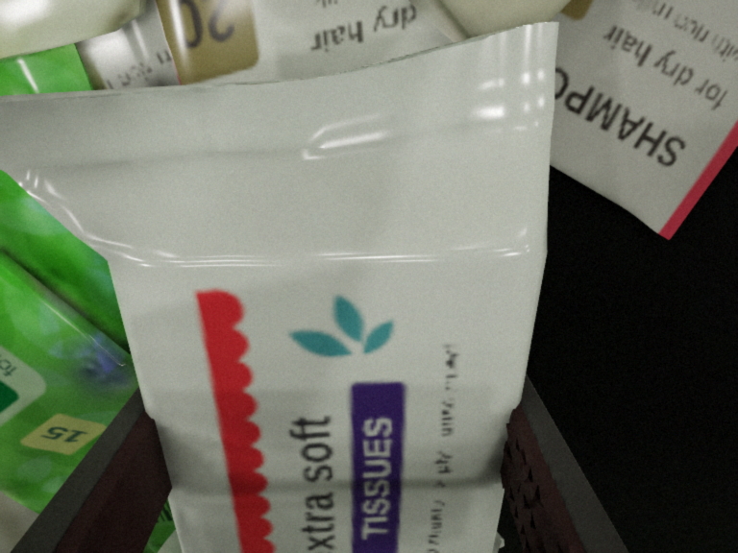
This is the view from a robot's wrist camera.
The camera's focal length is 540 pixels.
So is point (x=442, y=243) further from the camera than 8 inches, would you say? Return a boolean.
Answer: false
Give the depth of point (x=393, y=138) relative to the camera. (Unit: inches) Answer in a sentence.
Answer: Point (x=393, y=138) sits 3.6 inches from the camera.
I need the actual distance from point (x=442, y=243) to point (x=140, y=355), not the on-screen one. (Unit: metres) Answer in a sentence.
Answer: Between point (x=442, y=243) and point (x=140, y=355), the distance is 0.056 metres.
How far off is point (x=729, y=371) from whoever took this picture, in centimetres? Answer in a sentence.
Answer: Seen from the camera, point (x=729, y=371) lies at a depth of 20.5 centimetres.
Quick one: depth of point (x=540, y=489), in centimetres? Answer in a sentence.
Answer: Point (x=540, y=489) sits 8.9 centimetres from the camera.
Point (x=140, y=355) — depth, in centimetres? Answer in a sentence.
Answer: In camera coordinates, point (x=140, y=355) has a depth of 9.5 centimetres.
